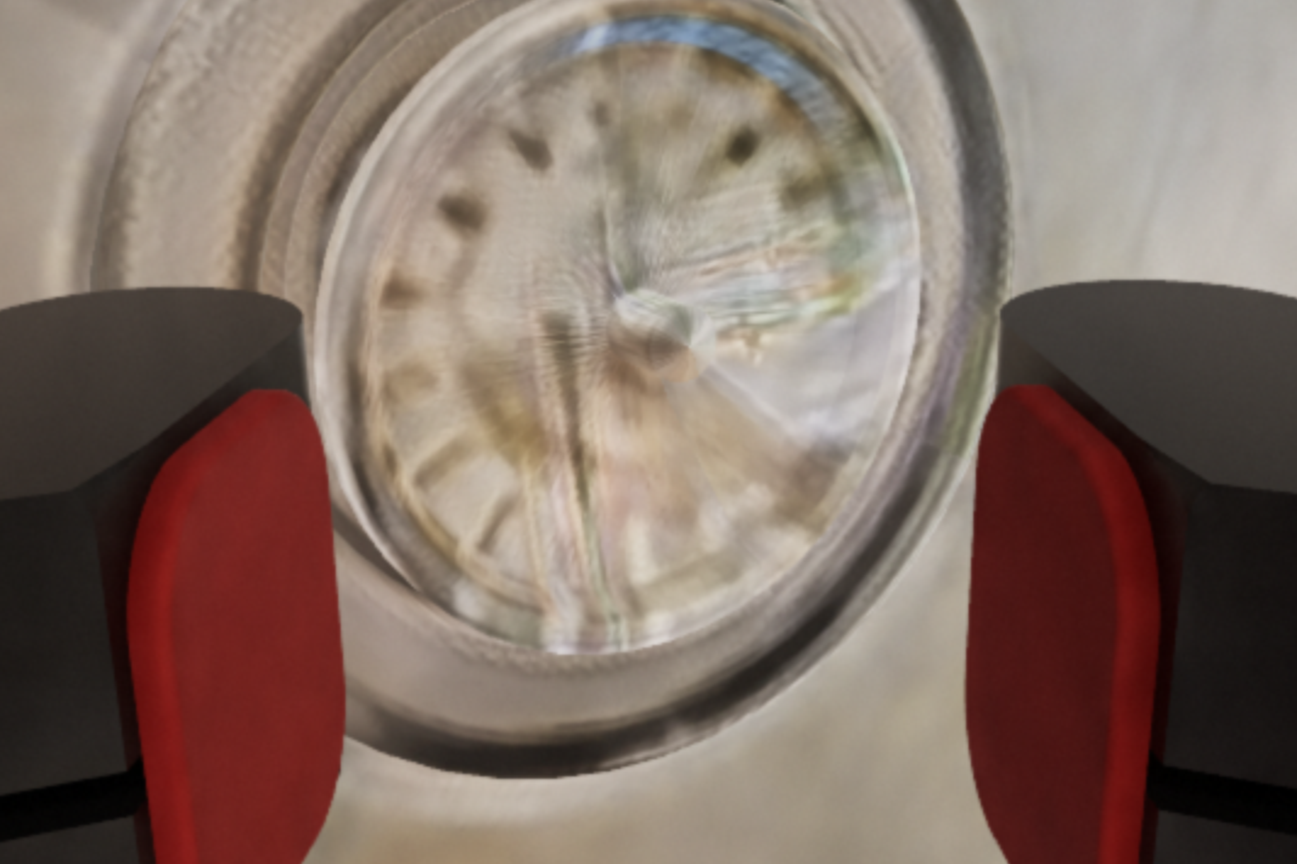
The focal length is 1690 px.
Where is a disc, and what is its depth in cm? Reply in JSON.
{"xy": [514, 249], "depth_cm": 17.9}
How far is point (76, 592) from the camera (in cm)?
9.3
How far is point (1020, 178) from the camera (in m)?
0.224
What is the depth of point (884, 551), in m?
0.226
